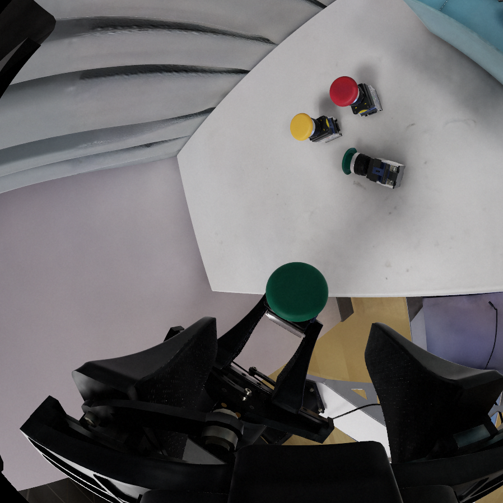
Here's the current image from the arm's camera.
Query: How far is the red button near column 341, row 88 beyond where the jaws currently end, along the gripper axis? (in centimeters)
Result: Looks like 17.8 cm.
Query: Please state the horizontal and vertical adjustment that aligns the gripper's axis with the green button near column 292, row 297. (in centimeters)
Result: Go 0.1 cm to the left and 0.6 cm up.
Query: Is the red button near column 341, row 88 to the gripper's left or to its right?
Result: Right, as far as I can tell.
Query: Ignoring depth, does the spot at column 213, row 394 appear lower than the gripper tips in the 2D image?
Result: Yes.
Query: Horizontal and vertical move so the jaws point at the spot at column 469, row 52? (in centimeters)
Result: Just 19.6 cm to the right and 23.6 cm up.
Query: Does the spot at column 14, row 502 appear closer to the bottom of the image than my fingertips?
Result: Yes.
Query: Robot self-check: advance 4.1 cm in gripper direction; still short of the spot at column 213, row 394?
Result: No.
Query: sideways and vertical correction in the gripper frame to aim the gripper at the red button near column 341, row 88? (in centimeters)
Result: To line the gripper up with the red button near column 341, row 88 in its own frame, it should move 5.6 cm to the right and 18.5 cm up.
